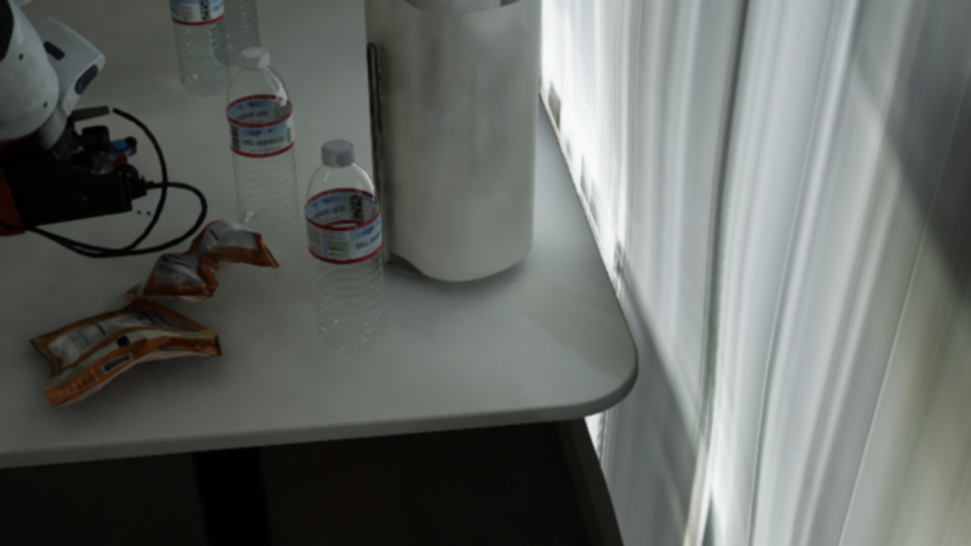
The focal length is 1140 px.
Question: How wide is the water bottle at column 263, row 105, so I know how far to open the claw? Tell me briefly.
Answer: Width-wise, the water bottle at column 263, row 105 comes in at 6.2 centimeters.

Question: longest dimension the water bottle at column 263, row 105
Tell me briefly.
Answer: Lengthwise, the water bottle at column 263, row 105 comes in at around 17.9 centimeters.

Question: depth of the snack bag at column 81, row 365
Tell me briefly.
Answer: Along the camera's viewing axis, the snack bag at column 81, row 365 is 97.3 centimeters out.

